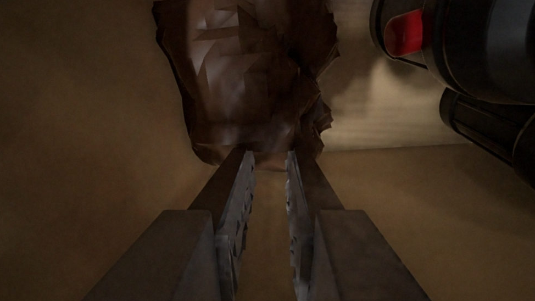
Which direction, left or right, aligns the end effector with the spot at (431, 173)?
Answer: Right.
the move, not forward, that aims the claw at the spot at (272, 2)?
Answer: 0.1 cm right, 5.0 cm up.
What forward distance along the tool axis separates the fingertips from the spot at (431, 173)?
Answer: 1.5 cm.
